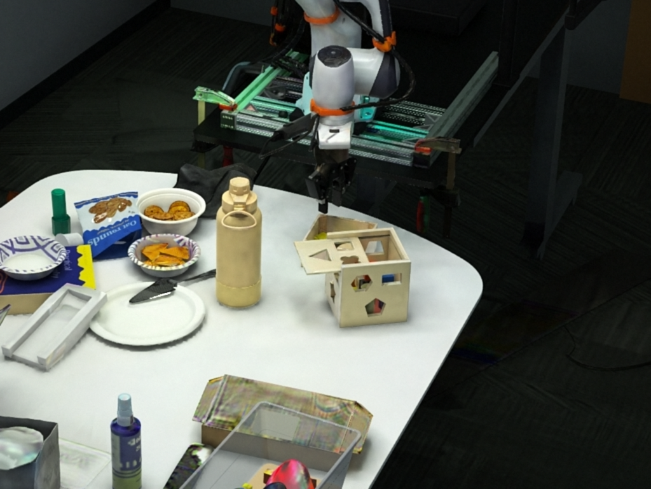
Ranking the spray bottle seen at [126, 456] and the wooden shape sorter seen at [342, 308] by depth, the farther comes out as the wooden shape sorter.
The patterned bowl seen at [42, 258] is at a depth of 3.60 metres.
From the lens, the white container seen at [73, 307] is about 3.47 metres away.
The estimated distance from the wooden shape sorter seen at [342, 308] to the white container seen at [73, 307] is 0.53 metres.
